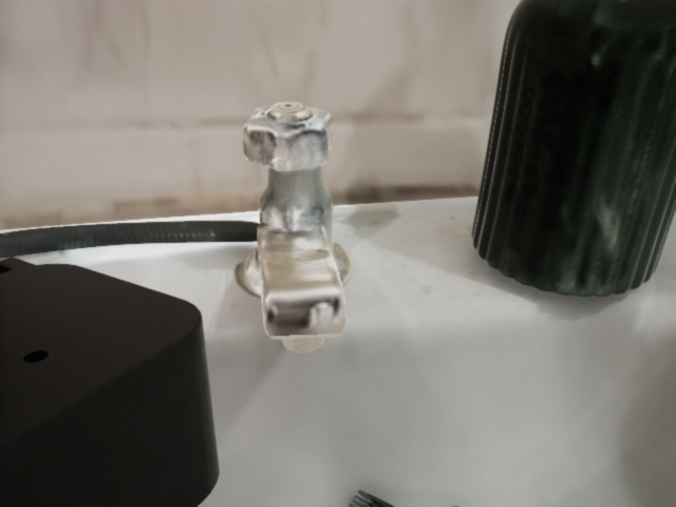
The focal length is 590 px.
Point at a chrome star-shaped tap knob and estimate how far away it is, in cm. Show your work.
Location: (294, 124)
Opposite edges: (242, 136), (334, 136)
Span in the image = 334 - 242 = 92 px
True span ~ 3.5 cm
Depth = focal length * true span / span in the image = 590 * 3.5 / 92 = 22.4 cm
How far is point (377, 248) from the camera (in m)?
0.270
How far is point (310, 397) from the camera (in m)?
0.241
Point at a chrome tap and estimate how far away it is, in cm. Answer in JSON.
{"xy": [287, 287], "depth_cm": 17.3}
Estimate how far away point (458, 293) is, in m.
0.241
